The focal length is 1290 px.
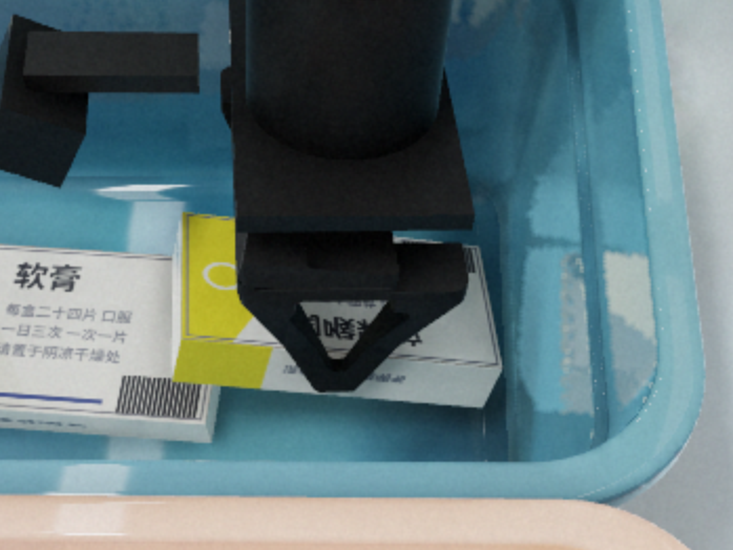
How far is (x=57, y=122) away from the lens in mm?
359

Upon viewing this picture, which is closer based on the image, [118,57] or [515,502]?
[515,502]

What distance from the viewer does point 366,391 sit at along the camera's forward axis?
1.455 feet

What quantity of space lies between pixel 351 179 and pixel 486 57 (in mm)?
137

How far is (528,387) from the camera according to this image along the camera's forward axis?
1.482 feet

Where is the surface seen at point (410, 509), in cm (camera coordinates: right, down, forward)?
(1.0, 5.2, 28.6)

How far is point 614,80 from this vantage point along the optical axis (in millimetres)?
374

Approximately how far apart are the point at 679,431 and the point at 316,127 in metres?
0.131

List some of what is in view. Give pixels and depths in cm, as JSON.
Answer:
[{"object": "white thin medicine box", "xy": [66, 311], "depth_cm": 48.8}]

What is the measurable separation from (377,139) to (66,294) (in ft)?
0.591

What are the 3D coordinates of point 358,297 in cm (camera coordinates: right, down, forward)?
(-0.2, 0.7, 37.2)

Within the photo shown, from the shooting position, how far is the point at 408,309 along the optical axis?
15.06 inches

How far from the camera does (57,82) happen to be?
362mm

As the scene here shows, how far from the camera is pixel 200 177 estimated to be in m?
0.536

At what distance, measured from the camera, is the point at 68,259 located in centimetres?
50.0

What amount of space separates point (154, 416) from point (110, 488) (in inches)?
6.67
